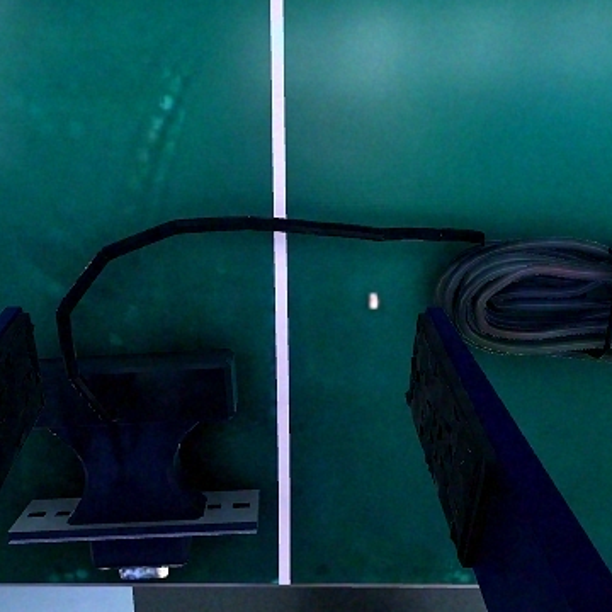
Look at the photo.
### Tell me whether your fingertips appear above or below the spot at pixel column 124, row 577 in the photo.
above

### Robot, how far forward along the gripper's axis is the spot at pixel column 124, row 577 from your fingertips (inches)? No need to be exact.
about 1 inch

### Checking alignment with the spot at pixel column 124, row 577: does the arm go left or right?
left

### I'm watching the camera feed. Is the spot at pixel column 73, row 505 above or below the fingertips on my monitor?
below

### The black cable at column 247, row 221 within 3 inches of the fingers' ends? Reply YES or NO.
YES

